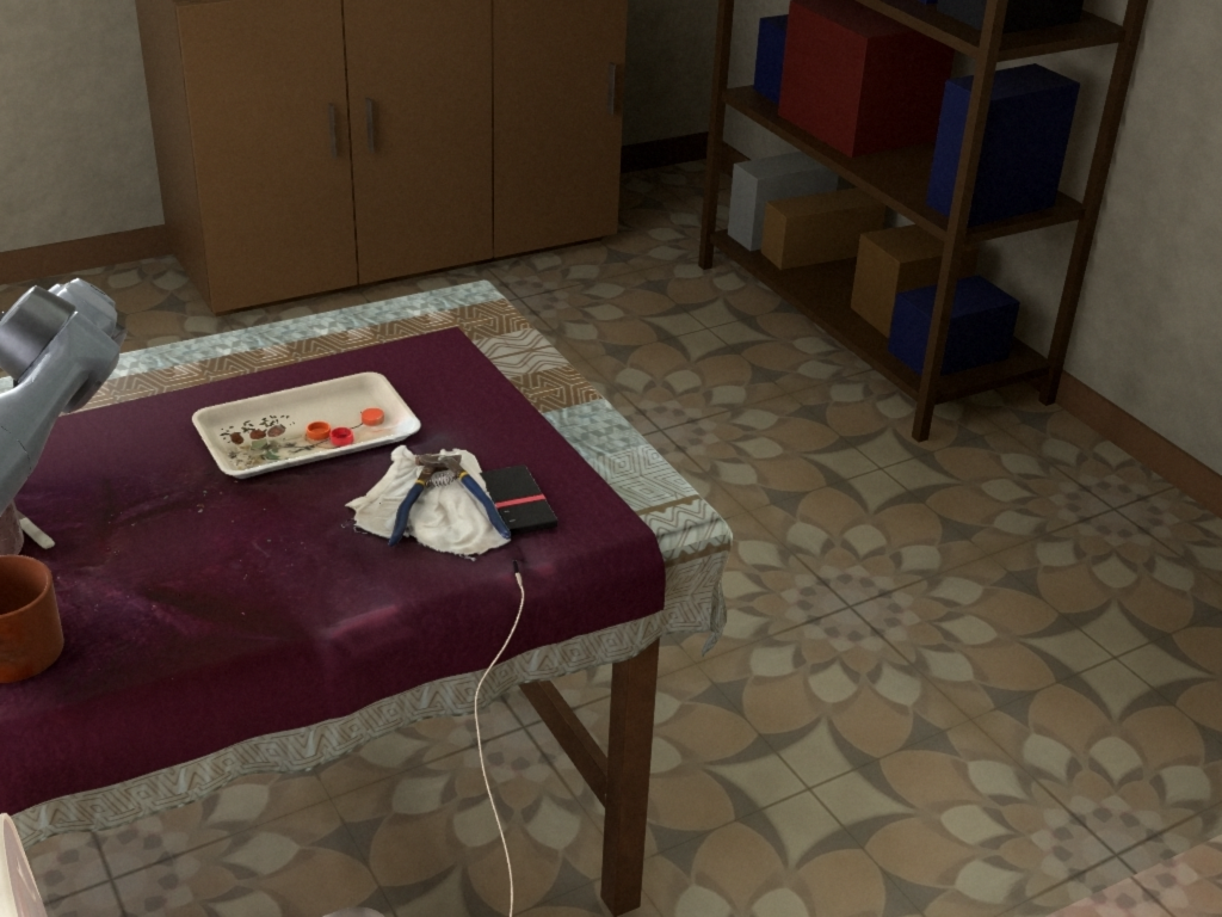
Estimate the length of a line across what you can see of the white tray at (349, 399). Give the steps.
Real size: about 28.7 cm
Edge pixels: (207, 446), (404, 403)
Apparent size = sqrt((404 - 207)^2 + (446 - 403)^2) = 202 px
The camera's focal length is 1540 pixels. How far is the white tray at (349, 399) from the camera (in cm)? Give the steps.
Distance = focal length * real size / apparent size = 1540 * 28.7 / 202 = 218.8 cm
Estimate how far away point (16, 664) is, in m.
1.731
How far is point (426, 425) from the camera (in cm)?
222.8
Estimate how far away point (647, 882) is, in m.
2.574
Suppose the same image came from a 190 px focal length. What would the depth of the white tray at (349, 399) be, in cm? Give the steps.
Distance = focal length * real size / apparent size = 190 * 28.7 / 202 = 27.0 cm
